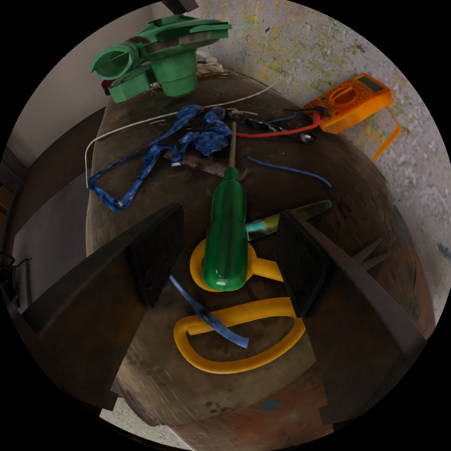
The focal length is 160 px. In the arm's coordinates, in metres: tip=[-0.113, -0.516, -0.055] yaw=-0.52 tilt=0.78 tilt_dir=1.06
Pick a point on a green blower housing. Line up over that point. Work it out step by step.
Green blower housing: at (171, 65)
Where the gripper would land: (229, 241)
Gap right in the picture ≈ -0.088 m
Gap up in the picture ≈ 0.208 m
Picture right, in the arm's axes = (cos(yaw), sin(yaw)) = (cos(-0.52), sin(-0.52)) = (0.868, -0.497)
Picture up, in the arm's axes = (-sin(yaw), cos(yaw)) = (0.497, 0.868)
Move = gap right × picture right + gap up × picture up = -0.088 × (0.868, -0.497) + 0.208 × (0.497, 0.868) = (0.027, 0.224) m
Target = tip + move = (-0.113, -0.516) + (0.027, 0.224) = (-0.086, -0.292) m
Distance to move = √(0.027² + 0.224²) = 0.226 m
Lined up before moving (within 0.02 m)? 0.226 ≥ 0.02, so no
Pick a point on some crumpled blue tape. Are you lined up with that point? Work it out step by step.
Crumpled blue tape: at (213, 128)
Where the gripper would land: (229, 241)
Gap right in the picture ≈ -0.021 m
Gap up in the picture ≈ 0.105 m
Picture right, in the arm's axes = (cos(yaw), sin(yaw)) = (cos(-0.52), sin(-0.52)) = (0.868, -0.497)
Picture up, in the arm's axes = (-sin(yaw), cos(yaw)) = (0.497, 0.868)
Move = gap right × picture right + gap up × picture up = -0.021 × (0.868, -0.497) + 0.105 × (0.497, 0.868) = (0.034, 0.102) m
Target = tip + move = (-0.113, -0.516) + (0.034, 0.102) = (-0.079, -0.414) m
Distance to move = √(0.034² + 0.102²) = 0.108 m
Lined up (within 0.02 m)? 0.108 ≥ 0.02, so no
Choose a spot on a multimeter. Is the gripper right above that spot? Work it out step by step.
Multimeter: at (336, 103)
Where the gripper would land: (229, 241)
Gap right in the picture ≈ 0.123 m
Gap up in the picture ≈ 0.167 m
Picture right, in the arm's axes = (cos(yaw), sin(yaw)) = (cos(-0.52), sin(-0.52)) = (0.868, -0.497)
Picture up, in the arm's axes = (-sin(yaw), cos(yaw)) = (0.497, 0.868)
Move = gap right × picture right + gap up × picture up = 0.123 × (0.868, -0.497) + 0.167 × (0.497, 0.868) = (0.190, 0.084) m
Target = tip + move = (-0.113, -0.516) + (0.190, 0.084) = (0.077, -0.432) m
Distance to move = √(0.190² + 0.084²) = 0.208 m
Lined up (within 0.02 m)? 0.208 ≥ 0.02, so no
